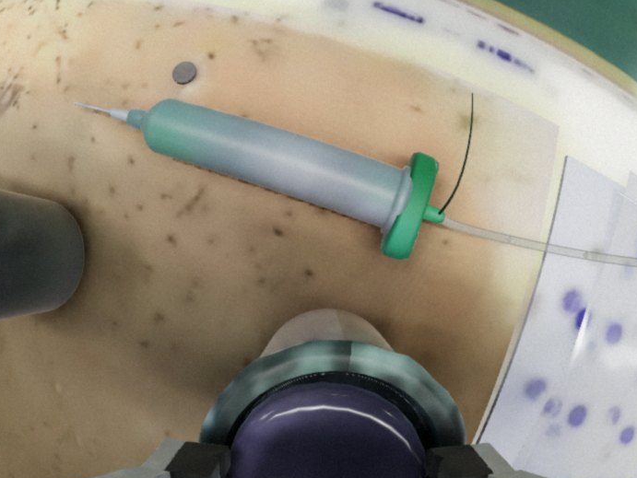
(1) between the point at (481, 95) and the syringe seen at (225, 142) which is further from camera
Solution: The point at (481, 95).
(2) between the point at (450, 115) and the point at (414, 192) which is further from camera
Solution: The point at (450, 115).
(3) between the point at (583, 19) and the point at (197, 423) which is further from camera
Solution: The point at (583, 19).
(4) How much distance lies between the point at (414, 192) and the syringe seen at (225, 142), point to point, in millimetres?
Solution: ~78 mm.
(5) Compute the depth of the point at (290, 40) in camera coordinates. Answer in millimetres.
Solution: ~187 mm.
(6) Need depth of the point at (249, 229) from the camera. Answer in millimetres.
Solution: ~182 mm.
